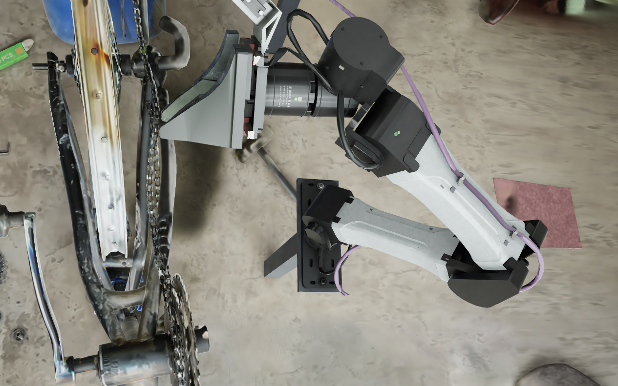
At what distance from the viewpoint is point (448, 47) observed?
1757 millimetres

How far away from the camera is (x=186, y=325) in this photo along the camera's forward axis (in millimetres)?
1303

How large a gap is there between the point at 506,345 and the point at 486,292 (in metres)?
0.962

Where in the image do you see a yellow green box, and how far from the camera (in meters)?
[9,53], 1.361 meters

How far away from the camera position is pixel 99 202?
612 millimetres

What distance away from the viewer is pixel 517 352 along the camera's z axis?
151.2 centimetres

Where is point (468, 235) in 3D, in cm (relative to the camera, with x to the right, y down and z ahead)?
(18.7, 5.0, 62.3)

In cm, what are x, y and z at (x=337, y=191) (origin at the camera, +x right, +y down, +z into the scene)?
(4.5, -0.3, 84.7)

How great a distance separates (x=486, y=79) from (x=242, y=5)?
141.9 cm

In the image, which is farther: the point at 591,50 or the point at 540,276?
the point at 591,50

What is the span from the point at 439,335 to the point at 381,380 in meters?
0.211

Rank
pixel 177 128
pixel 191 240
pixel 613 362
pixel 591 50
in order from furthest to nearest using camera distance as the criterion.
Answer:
1. pixel 591 50
2. pixel 613 362
3. pixel 191 240
4. pixel 177 128

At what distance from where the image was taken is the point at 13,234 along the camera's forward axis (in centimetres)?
126.0

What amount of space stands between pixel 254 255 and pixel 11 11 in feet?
2.992

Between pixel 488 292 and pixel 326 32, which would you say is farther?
pixel 326 32

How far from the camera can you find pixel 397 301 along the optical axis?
146.1 centimetres

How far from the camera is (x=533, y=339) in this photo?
1.536 meters

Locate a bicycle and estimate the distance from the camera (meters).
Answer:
(142,344), 0.589 meters

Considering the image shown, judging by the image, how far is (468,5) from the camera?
183.1 cm

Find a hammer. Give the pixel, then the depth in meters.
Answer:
(249, 145), 1.438 meters
